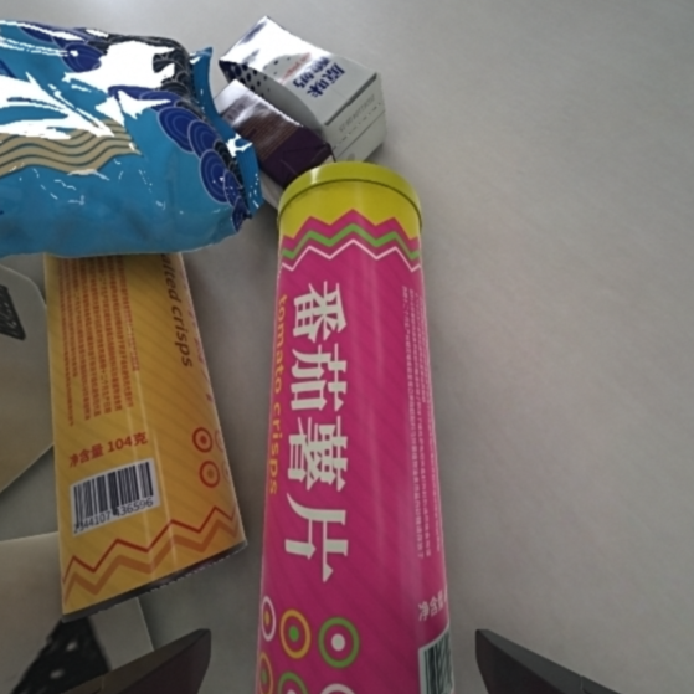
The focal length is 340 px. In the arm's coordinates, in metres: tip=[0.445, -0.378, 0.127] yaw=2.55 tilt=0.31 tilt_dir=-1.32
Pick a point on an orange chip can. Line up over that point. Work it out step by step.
Orange chip can: at (139, 361)
Going straight down, the gripper lands at: (366, 590)
Error right in the picture ≈ -0.087 m
Error up in the picture ≈ 0.097 m
Picture right, in the arm's axes = (cos(yaw), sin(yaw)) = (cos(2.55), sin(2.55)) = (-0.830, 0.558)
Picture up, in the arm's axes = (-sin(yaw), cos(yaw)) = (-0.558, -0.830)
Move = error right × picture right + error up × picture up = -0.087 × (-0.830, 0.558) + 0.097 × (-0.558, -0.830) = (0.018, -0.129) m
New position = tip + move = (0.445, -0.378) + (0.018, -0.129) = (0.463, -0.507) m
Length of the move = √(0.018² + (-0.129)²) = 0.130 m
Lined up to begin with (within 0.02 m)? 0.130 ≥ 0.02, so no
